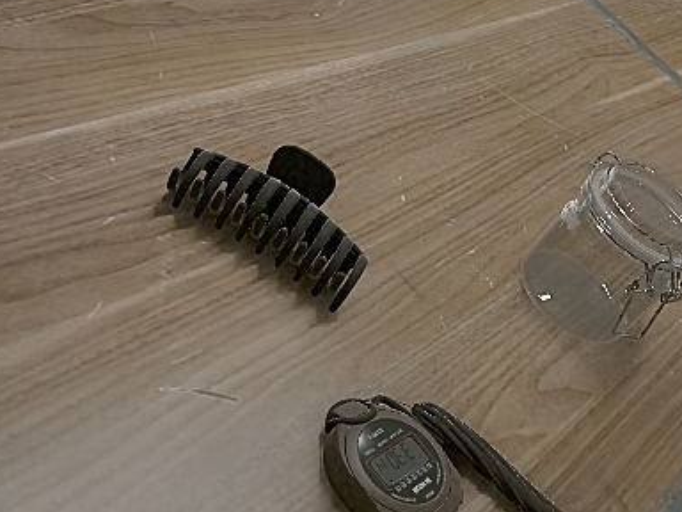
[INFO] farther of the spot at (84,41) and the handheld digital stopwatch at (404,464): The spot at (84,41)
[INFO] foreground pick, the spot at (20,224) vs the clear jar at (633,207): The spot at (20,224)
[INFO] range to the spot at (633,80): 929 mm
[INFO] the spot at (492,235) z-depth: 669 mm
